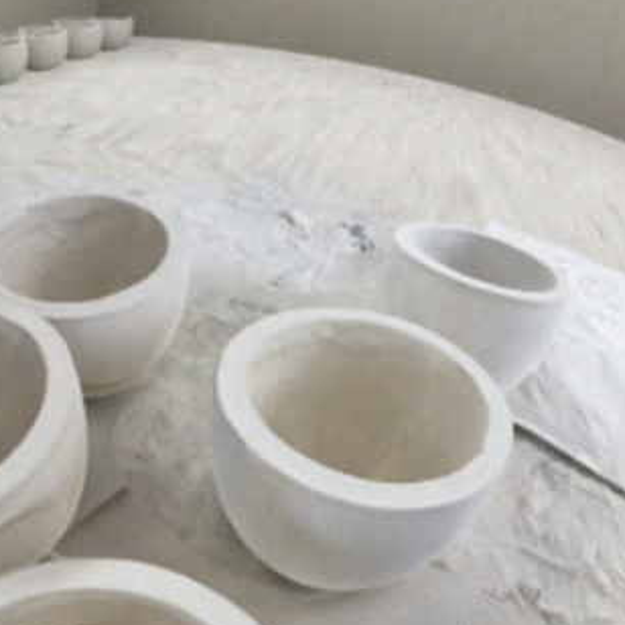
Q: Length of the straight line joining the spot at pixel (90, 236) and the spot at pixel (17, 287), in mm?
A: Somewhere around 108 millimetres.
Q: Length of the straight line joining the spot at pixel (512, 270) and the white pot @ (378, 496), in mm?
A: Somewhere around 468 millimetres.
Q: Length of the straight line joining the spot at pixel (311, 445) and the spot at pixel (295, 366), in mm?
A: Somewhere around 85 millimetres.
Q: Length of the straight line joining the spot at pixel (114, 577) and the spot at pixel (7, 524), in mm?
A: Somewhere around 82 millimetres.
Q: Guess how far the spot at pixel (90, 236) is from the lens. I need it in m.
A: The camera is 0.580 metres from the spot at pixel (90, 236).
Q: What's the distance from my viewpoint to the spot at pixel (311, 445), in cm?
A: About 49.2 centimetres from the camera.
